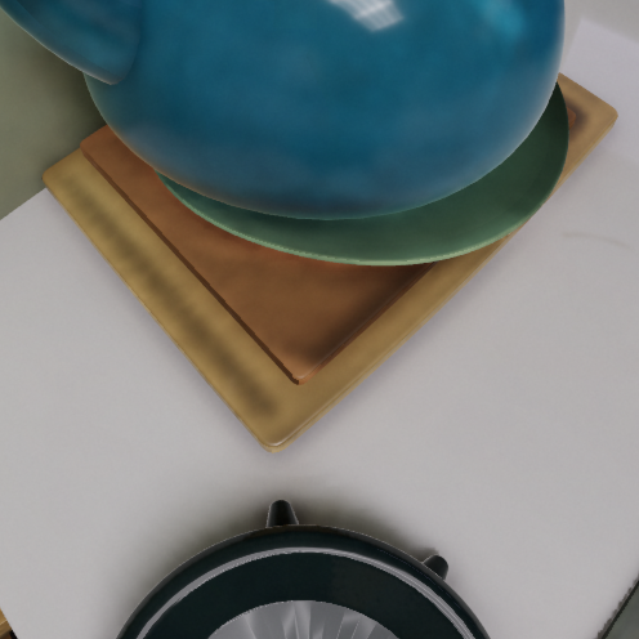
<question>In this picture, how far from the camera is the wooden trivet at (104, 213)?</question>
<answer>253 millimetres</answer>
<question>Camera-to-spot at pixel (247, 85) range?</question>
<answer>141 millimetres</answer>
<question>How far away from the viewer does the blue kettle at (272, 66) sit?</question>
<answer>136 millimetres</answer>
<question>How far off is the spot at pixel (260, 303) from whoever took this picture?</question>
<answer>221 millimetres</answer>
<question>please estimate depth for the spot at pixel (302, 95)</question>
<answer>141 millimetres</answer>
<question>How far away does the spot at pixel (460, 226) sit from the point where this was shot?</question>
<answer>220 millimetres</answer>
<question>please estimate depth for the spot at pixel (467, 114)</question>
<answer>151 millimetres</answer>
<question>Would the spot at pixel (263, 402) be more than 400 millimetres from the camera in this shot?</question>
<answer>no</answer>
